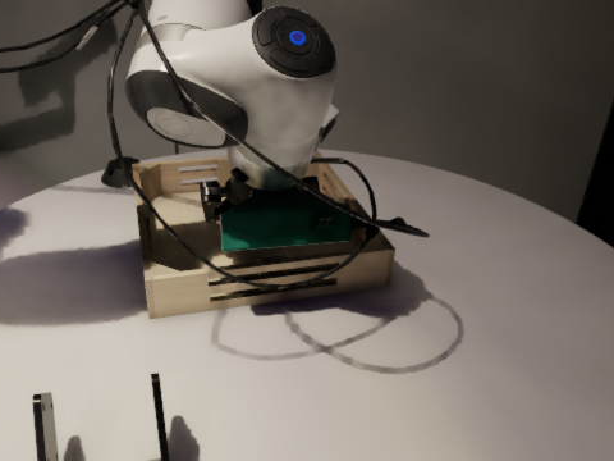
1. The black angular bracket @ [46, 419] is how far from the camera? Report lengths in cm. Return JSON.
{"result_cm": 43.7}
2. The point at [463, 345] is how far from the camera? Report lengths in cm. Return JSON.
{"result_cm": 63.1}
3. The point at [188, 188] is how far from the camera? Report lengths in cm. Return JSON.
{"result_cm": 89.7}
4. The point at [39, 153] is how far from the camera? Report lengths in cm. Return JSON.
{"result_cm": 151.0}
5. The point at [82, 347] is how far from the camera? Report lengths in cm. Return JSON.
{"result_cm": 59.9}
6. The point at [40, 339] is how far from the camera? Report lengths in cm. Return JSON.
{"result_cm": 60.5}
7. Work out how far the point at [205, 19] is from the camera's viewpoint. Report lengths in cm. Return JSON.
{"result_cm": 50.7}
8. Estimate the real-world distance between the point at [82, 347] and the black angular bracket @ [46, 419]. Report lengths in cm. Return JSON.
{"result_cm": 16.7}
